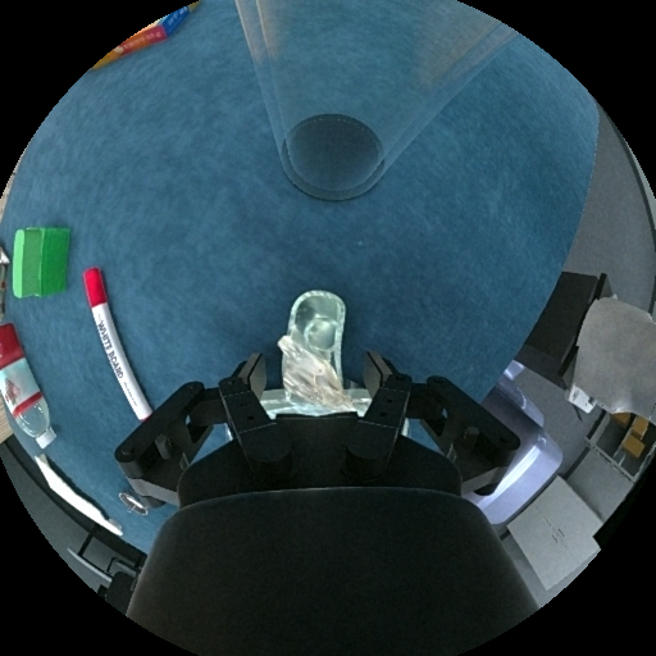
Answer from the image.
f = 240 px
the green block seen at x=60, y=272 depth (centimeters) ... 12.9
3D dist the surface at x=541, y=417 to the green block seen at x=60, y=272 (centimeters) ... 82.0
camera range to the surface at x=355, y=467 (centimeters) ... 5.5
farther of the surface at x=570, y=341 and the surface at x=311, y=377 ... surface at x=570, y=341
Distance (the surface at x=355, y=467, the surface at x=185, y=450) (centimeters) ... 7.0
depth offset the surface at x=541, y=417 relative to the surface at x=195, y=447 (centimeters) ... 28.3
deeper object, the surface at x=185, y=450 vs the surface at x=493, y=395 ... surface at x=493, y=395
